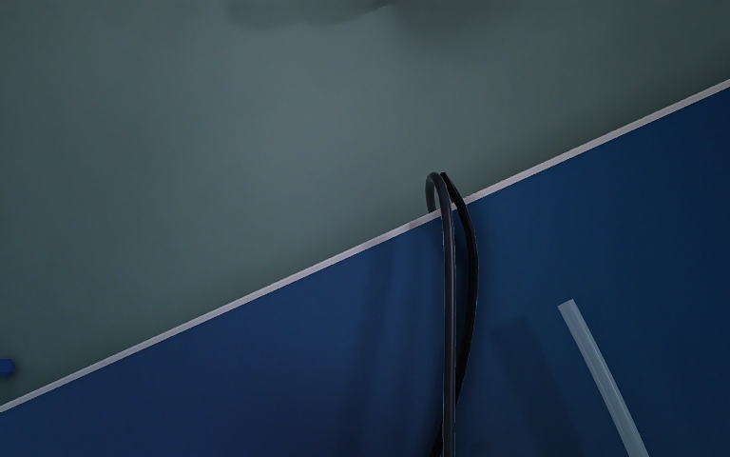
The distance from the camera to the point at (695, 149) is 305 mm.
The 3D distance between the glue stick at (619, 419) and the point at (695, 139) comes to 128 mm.
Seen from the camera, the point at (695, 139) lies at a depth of 306 mm.
